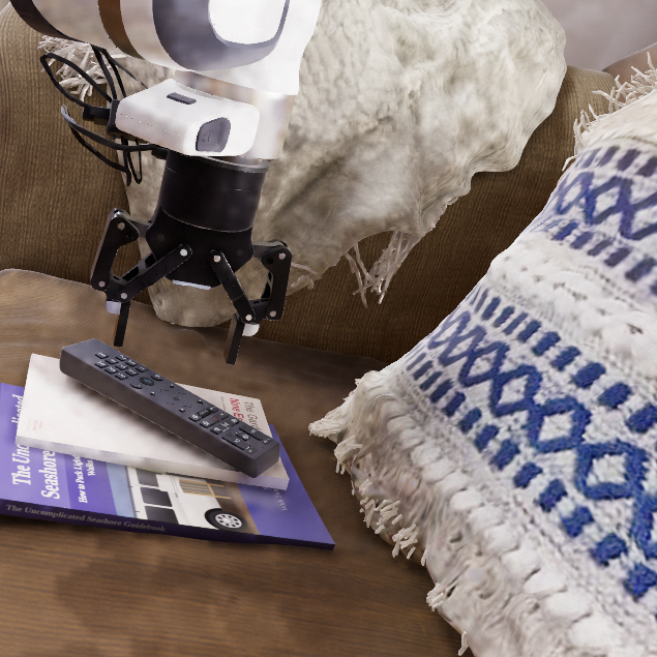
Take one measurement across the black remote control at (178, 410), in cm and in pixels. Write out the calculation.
True span ≈ 17.8 cm
Endpoints: (63, 346), (274, 464)
Span in pixels = √((274 − 63)² + (464 − 346)²) = 242 px
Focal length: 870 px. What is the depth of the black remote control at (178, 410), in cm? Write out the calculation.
Depth = focal length × true span ÷ span in pixels = 870 × 17.8 ÷ 242 = 64.0 cm
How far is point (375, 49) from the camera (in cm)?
78.8
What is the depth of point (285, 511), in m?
0.580
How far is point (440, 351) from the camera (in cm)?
64.0
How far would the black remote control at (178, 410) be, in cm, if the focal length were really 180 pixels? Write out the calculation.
Depth = focal length × true span ÷ span in pixels = 180 × 17.8 ÷ 242 = 13.2 cm
